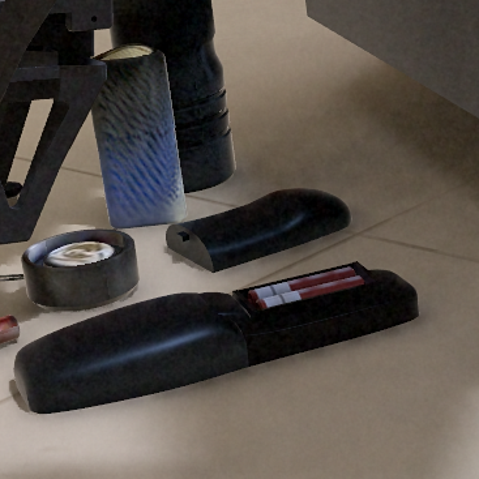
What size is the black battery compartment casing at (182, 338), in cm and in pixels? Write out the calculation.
Actual span: about 16.0 cm
Opposite edges: (15, 380), (408, 282)
Apparent span = sqrt((408 - 15)^2 + (380 - 282)^2) = 405 px
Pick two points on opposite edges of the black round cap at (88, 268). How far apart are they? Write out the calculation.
Actual span: about 4.8 cm
Opposite edges: (24, 279), (136, 261)
Apparent span = sqrt((136 - 24)^2 + (279 - 261)^2) = 113 px
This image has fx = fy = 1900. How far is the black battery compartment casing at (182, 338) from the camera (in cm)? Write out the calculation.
Depth = focal length * actual span / apparent span = 1900 * 16.0 / 405 = 75.1 cm
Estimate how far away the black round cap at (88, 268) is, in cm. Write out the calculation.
Depth = focal length * actual span / apparent span = 1900 * 4.8 / 113 = 80.7 cm
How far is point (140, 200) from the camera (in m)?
0.888
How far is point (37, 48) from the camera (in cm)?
73.5
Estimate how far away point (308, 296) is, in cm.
73.5
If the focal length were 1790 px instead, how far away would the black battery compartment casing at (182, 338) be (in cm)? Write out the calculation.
Depth = focal length * actual span / apparent span = 1790 * 16.0 / 405 = 70.7 cm
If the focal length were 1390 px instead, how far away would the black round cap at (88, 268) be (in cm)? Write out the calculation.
Depth = focal length * actual span / apparent span = 1390 * 4.8 / 113 = 59.0 cm
